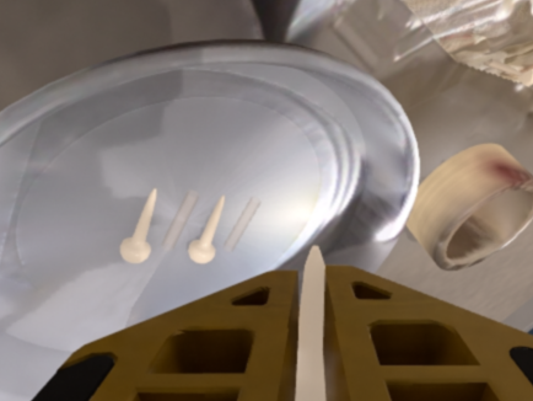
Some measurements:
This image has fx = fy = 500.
Say the depth of the cream tape roll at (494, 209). Tell me briefly.

It's roughly 416mm from the lens.

Quick one: is the cream tape roll leftward of the tool tip?

no

